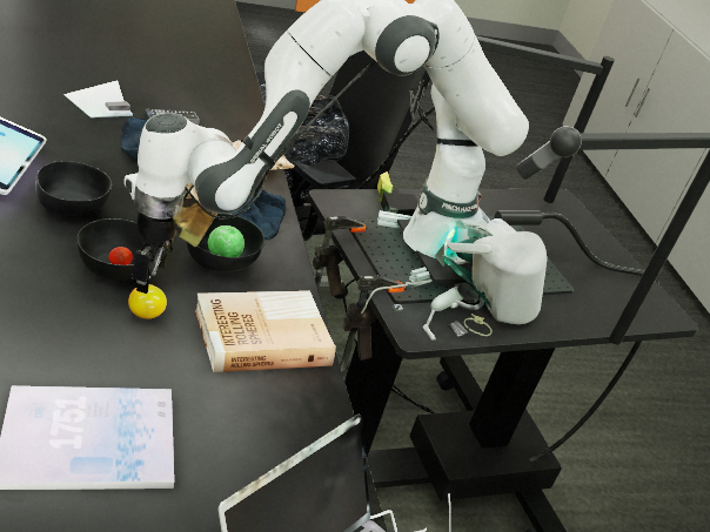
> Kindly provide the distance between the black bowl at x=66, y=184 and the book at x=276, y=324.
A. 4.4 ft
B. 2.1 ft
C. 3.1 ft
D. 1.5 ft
B.
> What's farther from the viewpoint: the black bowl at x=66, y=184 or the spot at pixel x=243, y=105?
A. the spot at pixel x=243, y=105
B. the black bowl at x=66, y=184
A.
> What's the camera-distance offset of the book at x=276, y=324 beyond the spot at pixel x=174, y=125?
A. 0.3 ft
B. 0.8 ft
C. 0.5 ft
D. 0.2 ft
B.
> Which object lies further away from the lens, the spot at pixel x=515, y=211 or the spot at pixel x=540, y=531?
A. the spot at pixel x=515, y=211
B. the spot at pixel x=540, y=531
B.
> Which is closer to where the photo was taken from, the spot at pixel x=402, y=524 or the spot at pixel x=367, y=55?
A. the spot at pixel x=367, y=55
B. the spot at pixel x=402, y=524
B.
